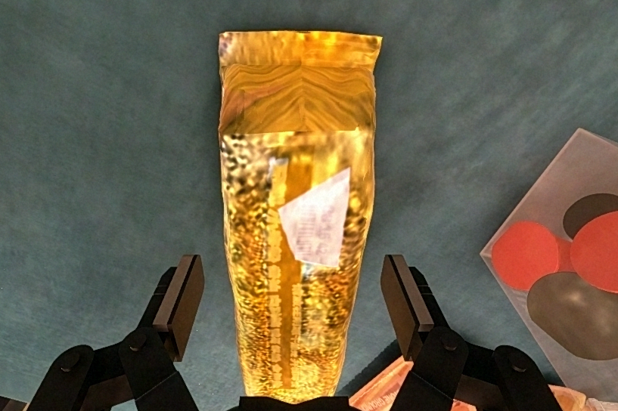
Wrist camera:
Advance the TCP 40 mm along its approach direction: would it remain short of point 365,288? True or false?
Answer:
false
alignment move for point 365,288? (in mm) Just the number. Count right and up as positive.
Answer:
(+46, -46)
